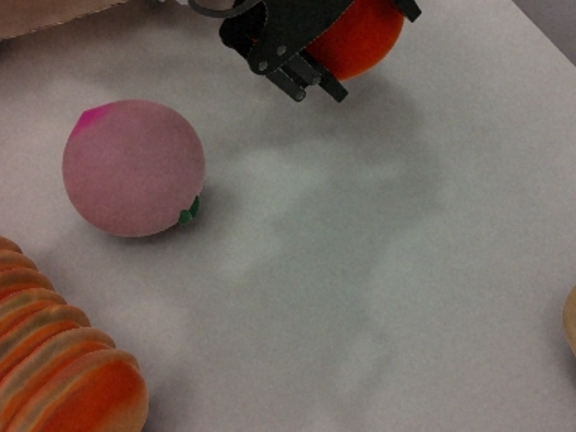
Is pixel column 419, row 407 nearer the camera than pixel column 309, row 215, or is it the reverse? Reply in plain English.

Pixel column 419, row 407 sits closer.

How far is the pink round toy located at column 162, row 180 from me, looking through this camera (meters)? Reply in plain English.

The camera is 0.397m from the pink round toy located at column 162, row 180.

Pixel column 255, row 393: less than 0.7m from camera?

Yep.

By what amount is pixel column 507, row 5 deeper than pixel column 336, row 342 (meters)? Reply in plain English.

0.183m, approximately.

Estimate the distance between the camera and pixel column 299, row 174. (in meters) Reply in plain English.

That's 0.460m.

Kindly provide the distance between pixel column 134, row 35 and the pink round toy located at column 162, row 180. (in meters) Reply in plain English.

That's roughly 0.192m.

Report the depth value at pixel column 134, row 35. (in meters) Reply in plain English.

Roughly 0.557m from the viewpoint.

